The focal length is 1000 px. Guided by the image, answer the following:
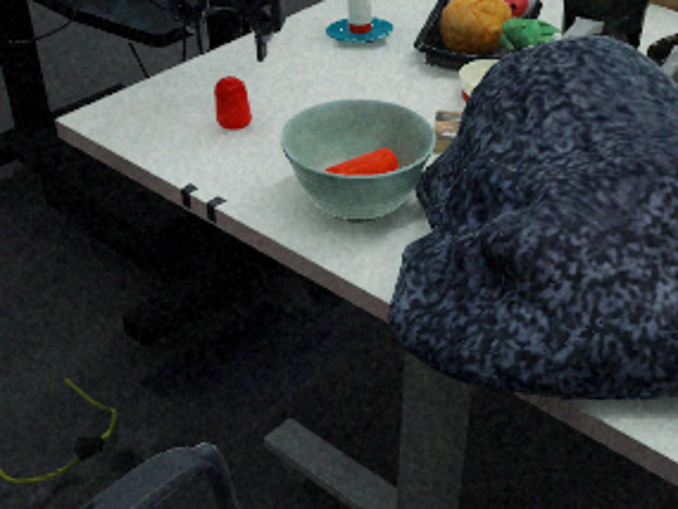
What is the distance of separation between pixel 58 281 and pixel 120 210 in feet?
0.906

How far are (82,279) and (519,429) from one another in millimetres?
1047

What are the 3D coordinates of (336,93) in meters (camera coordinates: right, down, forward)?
(-0.003, -0.213, 1.352)

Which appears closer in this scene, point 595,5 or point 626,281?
point 626,281

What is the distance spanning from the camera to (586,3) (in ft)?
4.749

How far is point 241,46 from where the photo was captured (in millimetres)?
1470

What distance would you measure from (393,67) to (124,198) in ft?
3.072

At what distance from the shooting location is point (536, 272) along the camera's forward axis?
2.813ft

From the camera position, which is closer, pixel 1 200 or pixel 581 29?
pixel 581 29

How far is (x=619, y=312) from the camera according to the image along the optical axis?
83.6cm

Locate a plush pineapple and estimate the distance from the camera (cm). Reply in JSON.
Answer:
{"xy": [462, 20], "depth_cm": 140.2}

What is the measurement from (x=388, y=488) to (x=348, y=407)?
314mm

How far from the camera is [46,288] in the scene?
225.9 cm

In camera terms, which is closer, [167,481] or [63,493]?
[167,481]

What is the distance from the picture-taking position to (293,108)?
1.321m

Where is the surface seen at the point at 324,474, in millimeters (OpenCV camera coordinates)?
(-24, 375, 1684)

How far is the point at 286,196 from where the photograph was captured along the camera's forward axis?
1154 mm

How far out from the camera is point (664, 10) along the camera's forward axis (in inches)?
61.64

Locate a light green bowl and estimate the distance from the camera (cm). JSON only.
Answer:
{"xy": [334, 143], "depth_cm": 115.9}
